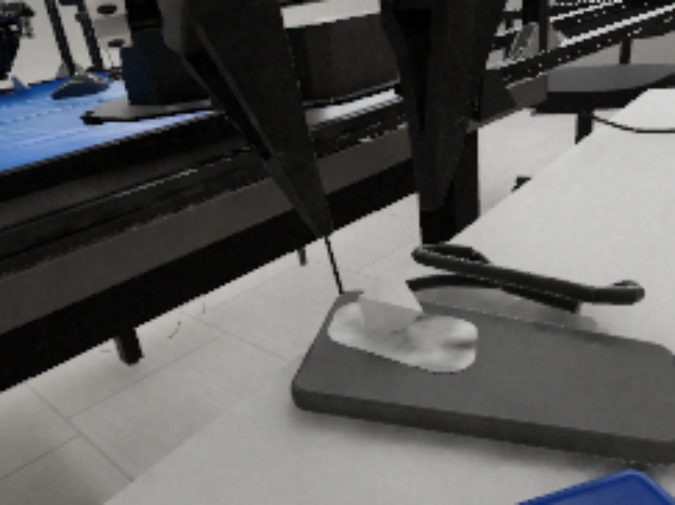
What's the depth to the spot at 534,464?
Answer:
Around 165 millimeters
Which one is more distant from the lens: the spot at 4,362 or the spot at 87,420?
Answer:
The spot at 87,420
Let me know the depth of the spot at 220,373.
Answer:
Around 1563 millimeters
